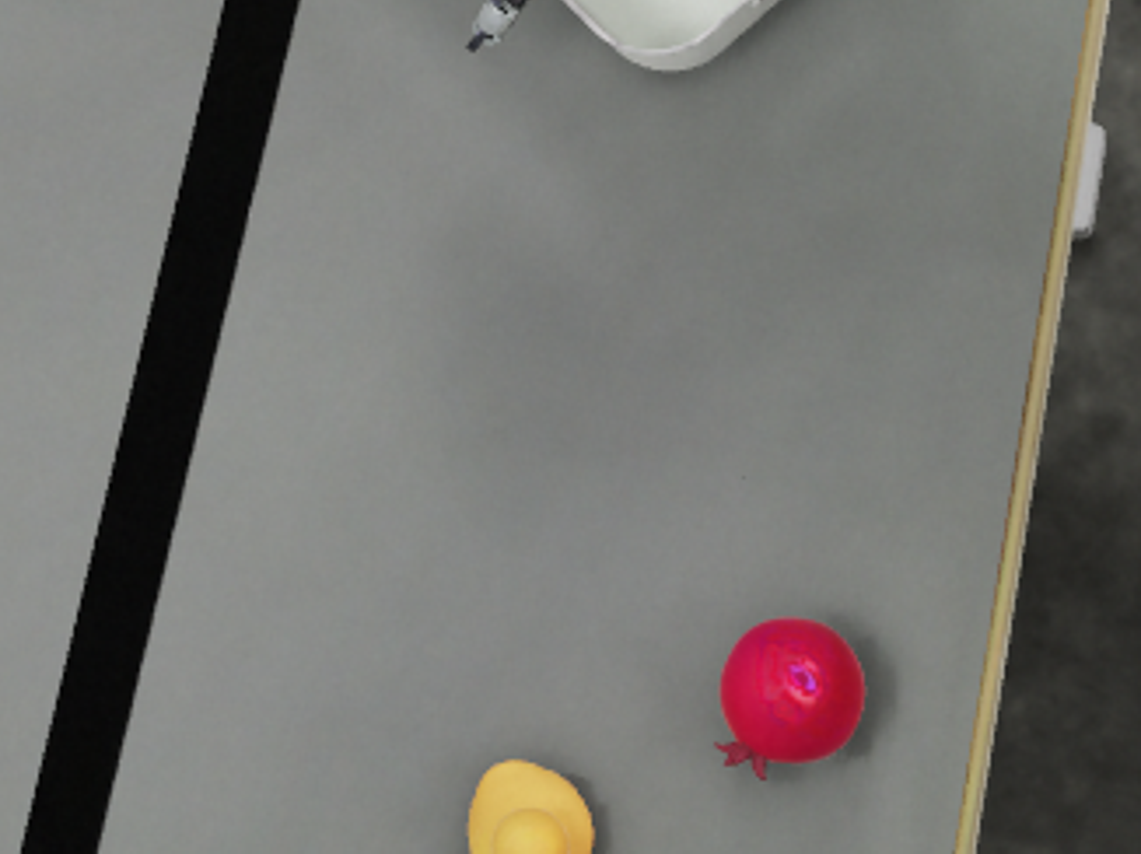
the pink round fruit at (803, 680) - width:
0.07 metres.
distance camera to the pink round fruit at (803, 680):
4.31 metres.
